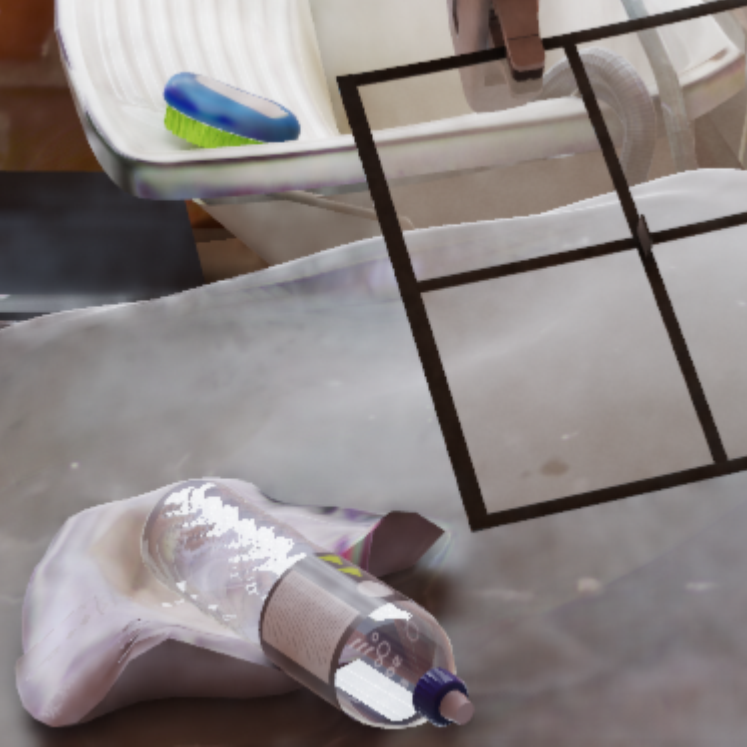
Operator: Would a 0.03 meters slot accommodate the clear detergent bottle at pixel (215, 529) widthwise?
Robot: no
